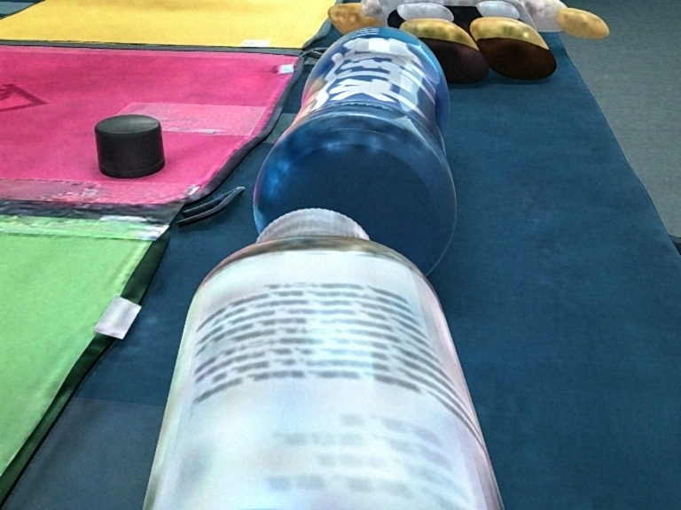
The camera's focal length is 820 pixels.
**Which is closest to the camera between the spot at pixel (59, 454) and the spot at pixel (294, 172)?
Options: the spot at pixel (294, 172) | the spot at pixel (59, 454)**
the spot at pixel (59, 454)

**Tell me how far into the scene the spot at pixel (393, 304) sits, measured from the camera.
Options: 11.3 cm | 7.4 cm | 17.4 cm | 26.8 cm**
17.4 cm

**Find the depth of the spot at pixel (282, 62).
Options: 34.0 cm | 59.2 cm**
59.2 cm

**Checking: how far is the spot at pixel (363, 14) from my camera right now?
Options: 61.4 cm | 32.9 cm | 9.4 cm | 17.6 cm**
61.4 cm

